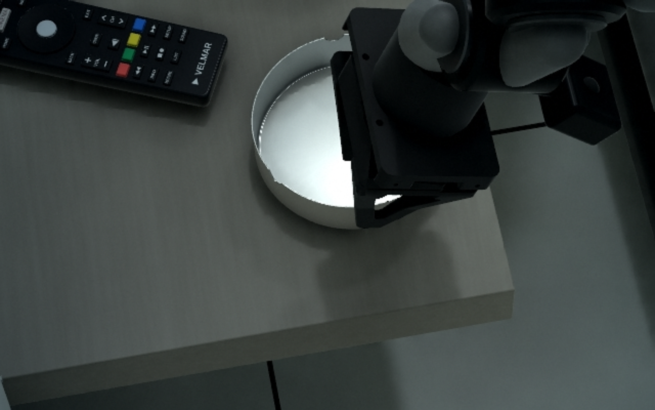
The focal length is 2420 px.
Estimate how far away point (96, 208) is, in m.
1.379
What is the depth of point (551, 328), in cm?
174.5
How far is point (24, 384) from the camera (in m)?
1.339
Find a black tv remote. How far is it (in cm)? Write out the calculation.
Location: (166, 65)
Edge pixels: (101, 86), (116, 11)
Span in the image = sqrt((116 - 101)^2 + (86 - 11)^2) = 76 px
Actual span ≈ 4.7 cm
Depth = focal length * actual span / span in the image = 2420 * 4.7 / 76 = 149.7 cm
